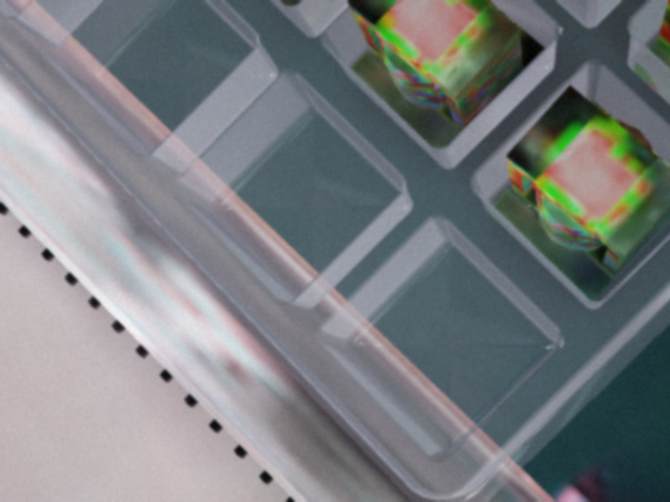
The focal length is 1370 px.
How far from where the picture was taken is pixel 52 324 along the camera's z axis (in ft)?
1.425

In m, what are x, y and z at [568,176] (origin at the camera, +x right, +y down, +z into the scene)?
(0.048, -0.015, 0.285)

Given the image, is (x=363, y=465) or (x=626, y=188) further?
(x=363, y=465)

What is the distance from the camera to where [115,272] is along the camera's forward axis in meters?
0.354

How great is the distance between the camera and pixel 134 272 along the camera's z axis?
353mm

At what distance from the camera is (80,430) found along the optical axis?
0.429 metres

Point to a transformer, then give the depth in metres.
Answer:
(585,165), 0.284 metres

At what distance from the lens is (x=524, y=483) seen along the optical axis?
33.3cm

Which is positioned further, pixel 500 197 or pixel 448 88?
pixel 500 197

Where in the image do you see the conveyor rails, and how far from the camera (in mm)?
[299, 441], 341 mm

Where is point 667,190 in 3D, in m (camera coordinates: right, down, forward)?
(0.068, -0.012, 0.282)

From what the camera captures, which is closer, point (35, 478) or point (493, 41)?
point (493, 41)

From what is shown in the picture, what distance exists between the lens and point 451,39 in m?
0.292

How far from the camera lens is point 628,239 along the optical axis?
0.282 meters

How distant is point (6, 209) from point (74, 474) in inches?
3.77

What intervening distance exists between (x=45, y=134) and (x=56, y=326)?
0.300 feet

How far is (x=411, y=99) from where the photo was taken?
0.324m

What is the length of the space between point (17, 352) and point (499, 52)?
0.211 metres

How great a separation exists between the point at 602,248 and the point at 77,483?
19.2 cm
